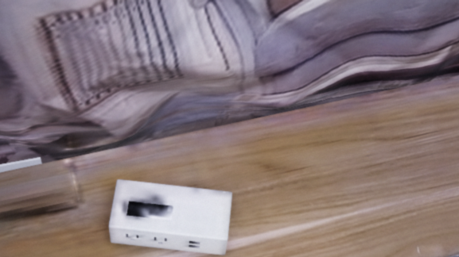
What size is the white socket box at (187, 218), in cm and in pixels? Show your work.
True span ≈ 14.1 cm
Endpoints: (111, 210), (229, 223)
Span in pixels = √((229 − 111)² + (223 − 210)²) = 119 px
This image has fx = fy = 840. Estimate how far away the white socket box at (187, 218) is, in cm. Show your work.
Depth = focal length × true span / span in pixels = 840 × 14.1 / 119 = 99.5 cm
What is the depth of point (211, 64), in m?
0.980
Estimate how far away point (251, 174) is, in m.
1.087
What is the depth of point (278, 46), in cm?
103.0
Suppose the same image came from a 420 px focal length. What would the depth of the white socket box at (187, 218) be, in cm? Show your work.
Depth = focal length × true span / span in pixels = 420 × 14.1 / 119 = 49.8 cm
